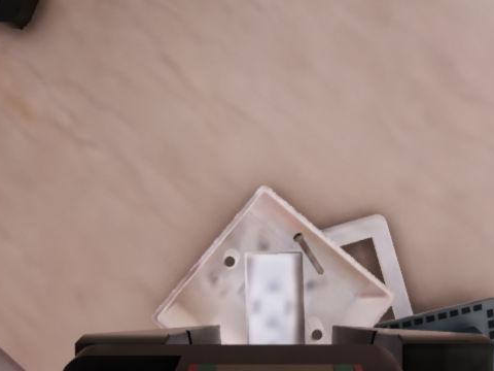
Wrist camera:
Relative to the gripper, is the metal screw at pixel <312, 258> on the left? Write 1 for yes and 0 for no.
0

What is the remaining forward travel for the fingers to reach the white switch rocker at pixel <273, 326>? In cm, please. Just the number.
5.4

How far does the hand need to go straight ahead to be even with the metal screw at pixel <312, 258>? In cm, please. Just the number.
5.4

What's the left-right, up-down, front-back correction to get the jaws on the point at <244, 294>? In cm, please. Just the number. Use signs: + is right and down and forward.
(-1.7, -0.1, 5.7)

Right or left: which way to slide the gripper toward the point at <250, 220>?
left

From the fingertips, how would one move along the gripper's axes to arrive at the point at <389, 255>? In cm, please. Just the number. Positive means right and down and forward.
(6.6, -2.2, 6.1)

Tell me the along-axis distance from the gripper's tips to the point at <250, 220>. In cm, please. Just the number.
5.9

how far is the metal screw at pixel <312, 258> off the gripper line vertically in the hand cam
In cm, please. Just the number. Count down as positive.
-2.2

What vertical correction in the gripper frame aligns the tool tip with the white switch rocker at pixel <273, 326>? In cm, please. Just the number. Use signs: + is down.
1.6

